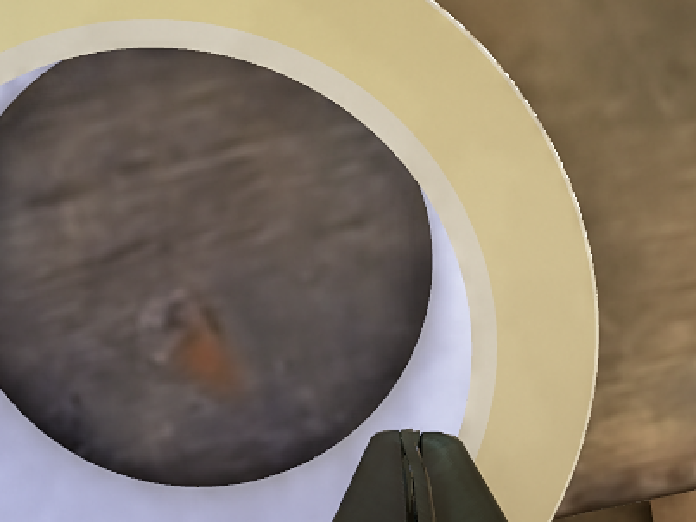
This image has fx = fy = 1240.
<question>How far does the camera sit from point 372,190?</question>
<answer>0.198 m.</answer>
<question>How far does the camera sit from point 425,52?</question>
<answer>0.146 m.</answer>
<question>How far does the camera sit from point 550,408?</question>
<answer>0.157 m.</answer>
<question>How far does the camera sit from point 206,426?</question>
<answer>0.207 m.</answer>
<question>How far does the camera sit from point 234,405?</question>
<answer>0.206 m.</answer>
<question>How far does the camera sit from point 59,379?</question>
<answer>0.204 m.</answer>
